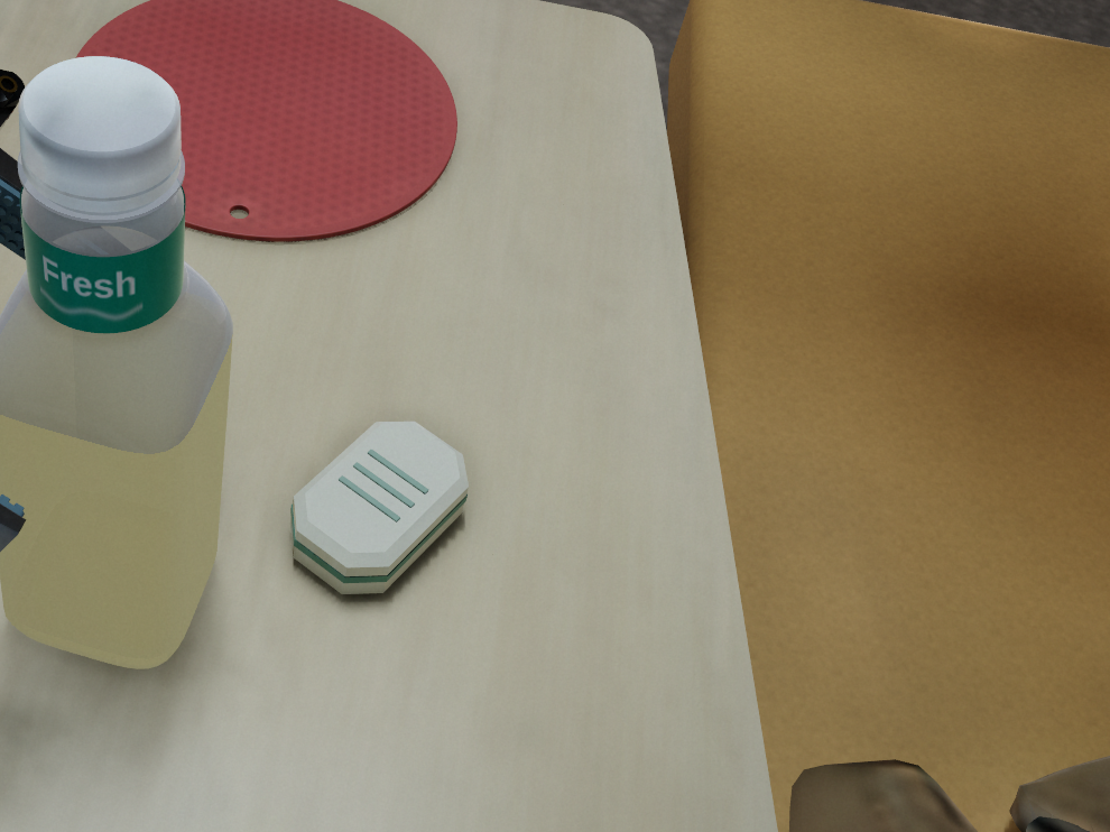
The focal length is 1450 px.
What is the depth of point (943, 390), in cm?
102.8
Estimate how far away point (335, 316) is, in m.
0.580
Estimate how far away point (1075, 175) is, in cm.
121.7
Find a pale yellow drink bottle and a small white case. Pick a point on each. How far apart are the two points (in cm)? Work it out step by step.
Pale yellow drink bottle: at (151, 345), depth ≈ 36.8 cm
Small white case: at (363, 508), depth ≈ 49.2 cm
Gap across the image ≈ 7.3 cm
Depth gap = 49.2 - 36.8 = 12.4 cm
Straight-line distance = sqrt(gap across the image^2 + depth gap^2) = sqrt(7.3^2 + 12.4^2) = 14.4 cm
